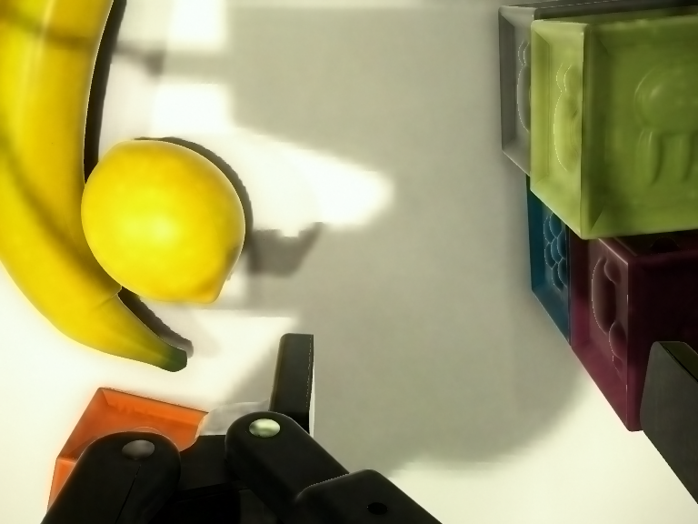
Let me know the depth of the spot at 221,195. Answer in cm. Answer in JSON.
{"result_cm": 26.1}
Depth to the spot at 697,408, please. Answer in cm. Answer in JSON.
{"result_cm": 14.1}
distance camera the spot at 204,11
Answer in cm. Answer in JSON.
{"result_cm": 27.5}
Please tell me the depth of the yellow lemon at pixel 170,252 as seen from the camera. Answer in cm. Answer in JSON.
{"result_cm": 25.1}
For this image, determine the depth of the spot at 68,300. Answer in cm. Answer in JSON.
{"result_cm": 27.6}
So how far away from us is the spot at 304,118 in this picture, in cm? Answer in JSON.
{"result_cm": 28.9}
